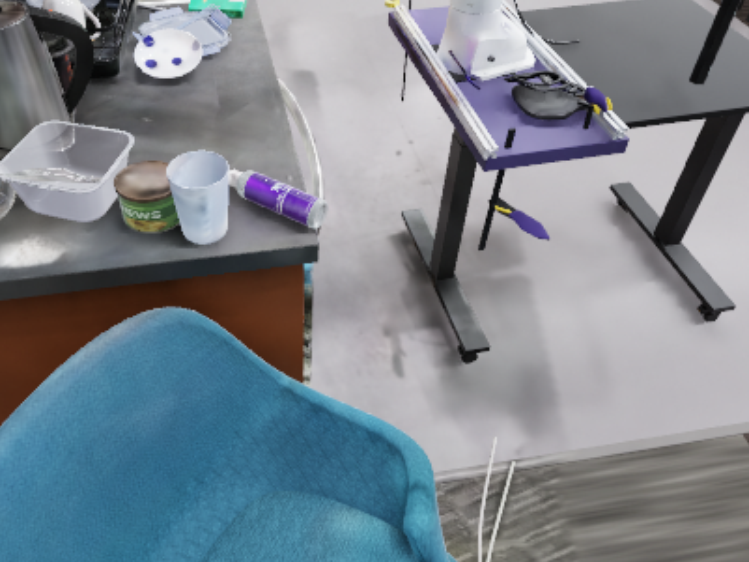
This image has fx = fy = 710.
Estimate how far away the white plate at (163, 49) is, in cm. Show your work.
Actual span ~ 13.7 cm
Edges: (134, 54), (201, 54)
Span in pixels = 201 - 134 = 67 px
Depth = focal length * actual span / span in pixels = 710 * 13.7 / 67 = 145.2 cm
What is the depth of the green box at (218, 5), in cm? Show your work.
Actual span ~ 13.5 cm
Edges: (188, 5), (246, 5)
Span in pixels = 246 - 188 = 58 px
Depth = focal length * actual span / span in pixels = 710 * 13.5 / 58 = 165.3 cm
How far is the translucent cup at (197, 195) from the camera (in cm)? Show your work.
Actual span ~ 13.7 cm
Edges: (197, 151), (197, 242)
Span in pixels = 242 - 151 = 91 px
Depth = focal length * actual span / span in pixels = 710 * 13.7 / 91 = 106.9 cm
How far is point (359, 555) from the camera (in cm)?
116.5
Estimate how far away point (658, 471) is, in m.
1.724
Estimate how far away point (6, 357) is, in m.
1.163
